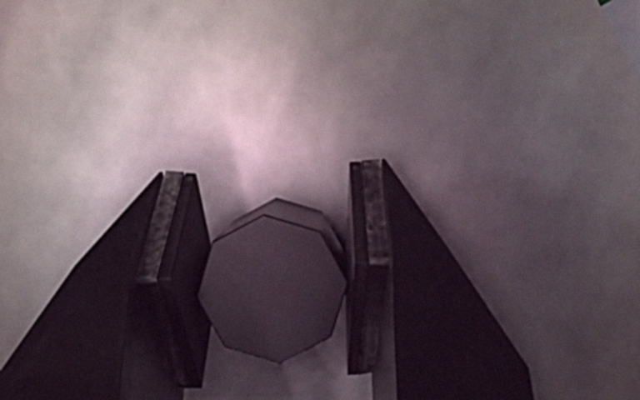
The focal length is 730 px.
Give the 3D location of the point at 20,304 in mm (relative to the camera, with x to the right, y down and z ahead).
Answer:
(-53, 19, 130)

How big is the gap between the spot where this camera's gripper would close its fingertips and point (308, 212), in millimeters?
5

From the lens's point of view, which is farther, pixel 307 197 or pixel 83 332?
pixel 307 197

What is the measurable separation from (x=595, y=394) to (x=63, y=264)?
0.318 ft

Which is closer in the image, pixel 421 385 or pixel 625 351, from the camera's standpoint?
pixel 421 385

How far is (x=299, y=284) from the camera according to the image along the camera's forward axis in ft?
0.34

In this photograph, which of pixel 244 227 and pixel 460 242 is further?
pixel 460 242

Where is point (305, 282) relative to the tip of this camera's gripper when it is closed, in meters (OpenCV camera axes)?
(0.004, 0.007, -0.016)

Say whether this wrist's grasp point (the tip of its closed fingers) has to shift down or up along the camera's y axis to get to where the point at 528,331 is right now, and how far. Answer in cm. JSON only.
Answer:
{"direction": "down", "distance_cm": 1.9}

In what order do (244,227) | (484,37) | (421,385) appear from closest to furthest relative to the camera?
(421,385) → (244,227) → (484,37)

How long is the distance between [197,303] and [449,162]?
50mm

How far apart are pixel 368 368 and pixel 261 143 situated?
0.04m

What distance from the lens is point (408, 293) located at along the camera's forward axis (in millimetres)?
89

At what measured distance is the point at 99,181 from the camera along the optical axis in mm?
128

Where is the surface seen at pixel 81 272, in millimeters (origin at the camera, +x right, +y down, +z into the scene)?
(-30, 9, 91)

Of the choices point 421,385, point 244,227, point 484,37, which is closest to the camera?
point 421,385

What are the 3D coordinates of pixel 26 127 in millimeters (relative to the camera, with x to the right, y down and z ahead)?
(-51, -12, 127)

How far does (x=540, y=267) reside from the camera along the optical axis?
0.421 ft

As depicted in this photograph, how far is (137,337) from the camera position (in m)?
0.09

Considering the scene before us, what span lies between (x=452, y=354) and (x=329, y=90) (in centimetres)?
5.8

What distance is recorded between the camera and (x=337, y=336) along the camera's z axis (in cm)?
13.0

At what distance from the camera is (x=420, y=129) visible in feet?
0.41

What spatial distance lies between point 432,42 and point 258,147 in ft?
0.11

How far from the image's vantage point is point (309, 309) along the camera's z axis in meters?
0.10

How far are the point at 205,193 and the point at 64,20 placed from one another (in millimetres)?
38

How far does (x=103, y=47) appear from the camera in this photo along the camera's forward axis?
0.13 m

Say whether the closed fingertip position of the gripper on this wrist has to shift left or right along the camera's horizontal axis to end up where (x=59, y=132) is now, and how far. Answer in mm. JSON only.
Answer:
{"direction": "left", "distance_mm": 39}
